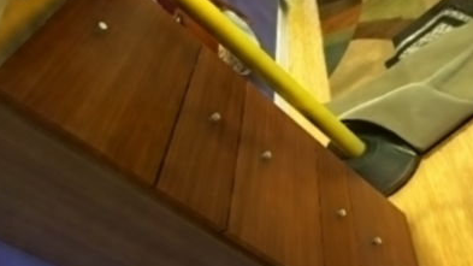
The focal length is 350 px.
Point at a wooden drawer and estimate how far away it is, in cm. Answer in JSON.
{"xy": [72, 81], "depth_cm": 43.9}
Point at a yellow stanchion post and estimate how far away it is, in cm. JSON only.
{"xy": [370, 154], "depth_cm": 108.8}
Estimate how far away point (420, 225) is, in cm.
89.9
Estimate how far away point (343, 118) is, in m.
1.179
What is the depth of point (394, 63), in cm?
129.3
